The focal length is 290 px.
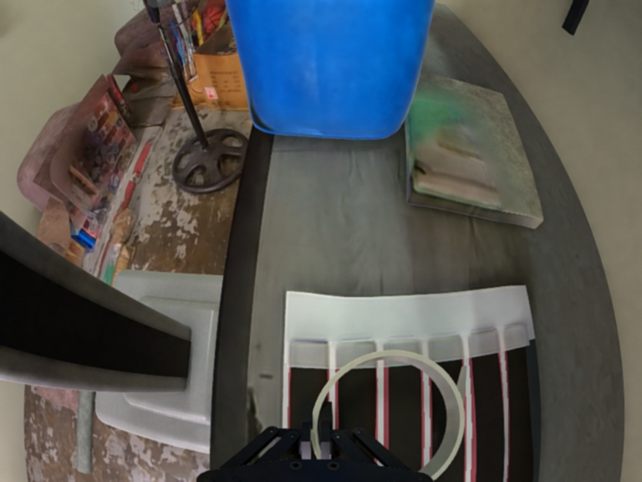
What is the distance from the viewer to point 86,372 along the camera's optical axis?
0.282 m

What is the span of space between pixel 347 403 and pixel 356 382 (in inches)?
0.66

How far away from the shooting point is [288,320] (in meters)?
0.214

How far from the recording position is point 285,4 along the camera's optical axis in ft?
0.514

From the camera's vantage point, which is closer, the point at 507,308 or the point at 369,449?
the point at 369,449

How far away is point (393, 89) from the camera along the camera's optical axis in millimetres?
222

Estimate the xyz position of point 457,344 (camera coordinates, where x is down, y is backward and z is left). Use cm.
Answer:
(8.0, -20.1, -10.6)

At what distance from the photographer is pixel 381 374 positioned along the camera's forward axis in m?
0.195

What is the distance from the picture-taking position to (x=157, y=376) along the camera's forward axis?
47.1 cm

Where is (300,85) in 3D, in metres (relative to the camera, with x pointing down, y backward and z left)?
(-0.134, -0.230, 0.018)

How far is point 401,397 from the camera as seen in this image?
0.185 m

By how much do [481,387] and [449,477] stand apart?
0.075 meters

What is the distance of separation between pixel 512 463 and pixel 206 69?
1759 millimetres

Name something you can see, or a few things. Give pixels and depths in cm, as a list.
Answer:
- white sheet (471, 323): 21.0 cm
- stand fan (216, 155): 129.2 cm
- cream masking tape roll (443, 377): 14.0 cm
- black strap (522, 445): 15.8 cm
- flat square slab (481, 142): 28.1 cm

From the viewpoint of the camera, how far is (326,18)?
0.166 m

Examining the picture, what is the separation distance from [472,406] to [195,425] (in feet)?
2.202

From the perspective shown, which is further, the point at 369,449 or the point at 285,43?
the point at 285,43
